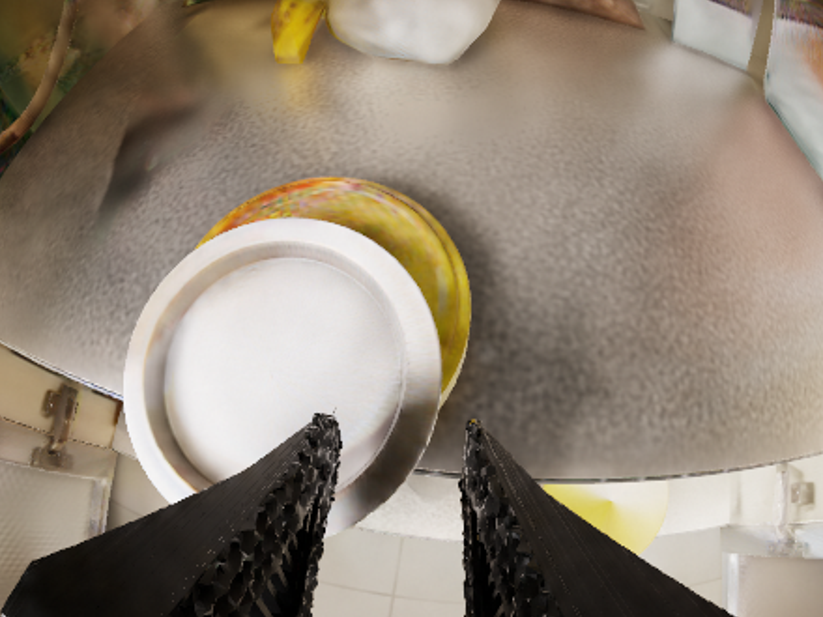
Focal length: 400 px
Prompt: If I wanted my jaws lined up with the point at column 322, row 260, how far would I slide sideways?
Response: 3.1 centimeters left.

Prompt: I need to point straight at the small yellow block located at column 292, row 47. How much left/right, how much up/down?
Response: 9.2 centimeters left / 13.8 centimeters up.

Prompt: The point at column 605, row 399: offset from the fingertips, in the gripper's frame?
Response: 7.5 centimeters right / 2.1 centimeters down / 3.9 centimeters forward.

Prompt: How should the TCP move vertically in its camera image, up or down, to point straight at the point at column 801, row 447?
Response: Down.

